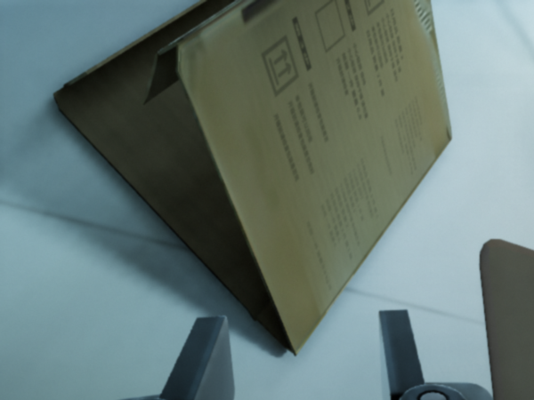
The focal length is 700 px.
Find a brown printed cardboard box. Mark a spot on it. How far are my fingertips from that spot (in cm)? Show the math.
Where the fingertips would meet: at (305, 349), depth ≈ 16.5 cm
Brown printed cardboard box: at (238, 87), depth ≈ 36.4 cm
Forward = object depth - fingertip depth = 36.4 - 16.5 = 19.9 cm
Right of the fingertips ≈ -4.5 cm
Down from the fingertips ≈ -9.7 cm
Distance = √(forward² + right² + down²) = √(19.9² + (-4.5)² + (-9.7)²) = 22.6 cm
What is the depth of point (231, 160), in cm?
36.4
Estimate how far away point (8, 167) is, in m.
0.371
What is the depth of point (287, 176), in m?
0.406
